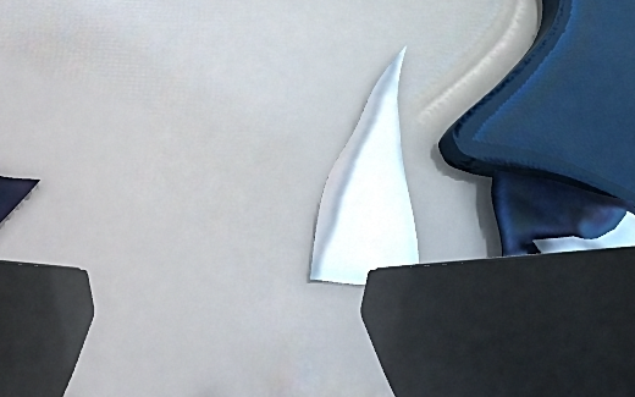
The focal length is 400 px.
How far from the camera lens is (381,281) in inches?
3.10

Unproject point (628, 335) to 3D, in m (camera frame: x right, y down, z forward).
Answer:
(0.021, 0.010, 0.038)

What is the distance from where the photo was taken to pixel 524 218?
0.666ft

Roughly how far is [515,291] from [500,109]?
183mm

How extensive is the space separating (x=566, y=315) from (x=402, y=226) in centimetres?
15.4

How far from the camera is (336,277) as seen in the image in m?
0.18

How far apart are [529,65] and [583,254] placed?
21.0 centimetres

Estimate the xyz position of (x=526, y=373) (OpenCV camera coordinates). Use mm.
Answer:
(19, 16, 48)

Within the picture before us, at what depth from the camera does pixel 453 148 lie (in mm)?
204

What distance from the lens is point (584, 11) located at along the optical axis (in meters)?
0.24

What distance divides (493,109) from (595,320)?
0.617 ft

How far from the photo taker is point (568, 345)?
43 mm

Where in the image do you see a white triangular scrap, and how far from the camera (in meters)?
(369, 207), 0.196 meters

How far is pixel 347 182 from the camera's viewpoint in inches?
7.82

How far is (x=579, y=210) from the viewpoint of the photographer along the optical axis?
205 mm
